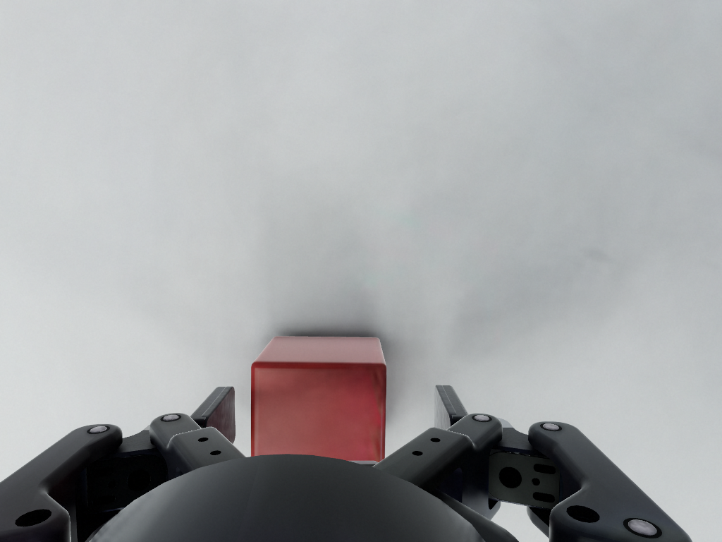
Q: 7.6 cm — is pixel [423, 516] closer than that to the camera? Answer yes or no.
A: yes
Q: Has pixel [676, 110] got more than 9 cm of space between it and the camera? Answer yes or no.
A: yes
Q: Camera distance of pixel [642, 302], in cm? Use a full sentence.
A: Relative to the camera, pixel [642, 302] sits at a depth of 22.7 cm.
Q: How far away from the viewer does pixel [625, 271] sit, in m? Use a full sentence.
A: The distance between the lens and pixel [625, 271] is 0.226 m.
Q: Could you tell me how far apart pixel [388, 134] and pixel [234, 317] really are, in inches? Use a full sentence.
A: The direct distance between pixel [388, 134] and pixel [234, 317] works out to 4.3 in.
